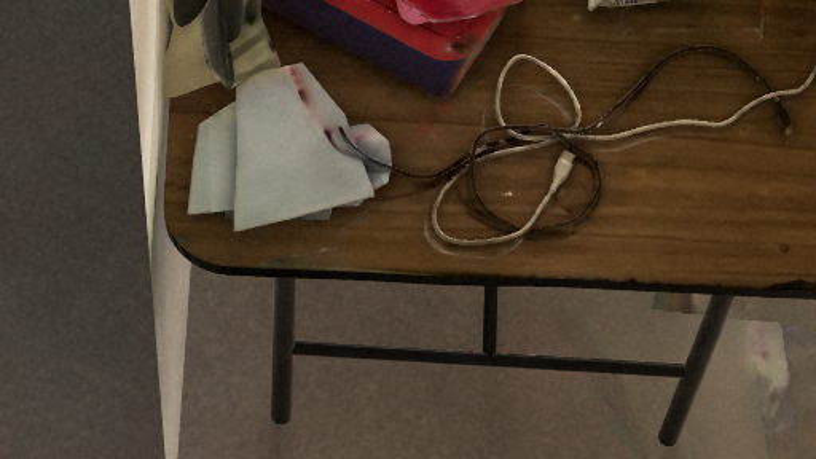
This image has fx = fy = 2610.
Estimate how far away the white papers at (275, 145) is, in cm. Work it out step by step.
Physical size ≈ 16.4 cm
Opposite edges: (193, 157), (379, 132)
Size in pixels = √((379 - 193)² + (157 - 132)²) = 188 px
Depth = focal length × physical size / size in pixels = 2610 × 16.4 / 188 = 227.7 cm
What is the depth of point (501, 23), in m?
2.370
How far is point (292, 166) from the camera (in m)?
2.251
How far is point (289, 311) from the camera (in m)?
2.675
